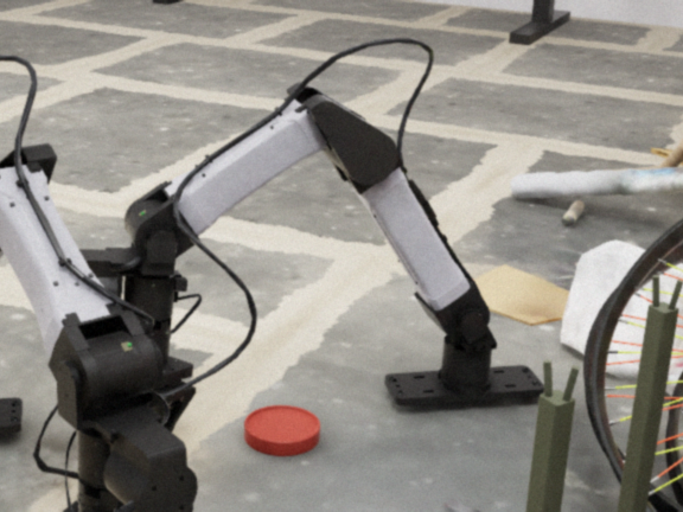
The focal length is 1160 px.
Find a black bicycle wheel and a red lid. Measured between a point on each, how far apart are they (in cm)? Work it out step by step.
Black bicycle wheel: pixel (643, 263), depth ≈ 135.3 cm
Red lid: pixel (292, 430), depth ≈ 138.8 cm
Difference across the image ≈ 45.6 cm
Depth difference = 138.8 - 135.3 = 3.5 cm
Straight-line distance = sqrt(difference across the image^2 + depth difference^2) = sqrt(45.6^2 + 3.5^2) = 45.7 cm
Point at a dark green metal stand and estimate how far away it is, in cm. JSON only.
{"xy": [644, 449], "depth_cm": 96.8}
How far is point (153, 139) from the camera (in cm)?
263.4
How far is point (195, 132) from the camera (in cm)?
270.3
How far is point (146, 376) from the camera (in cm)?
98.4
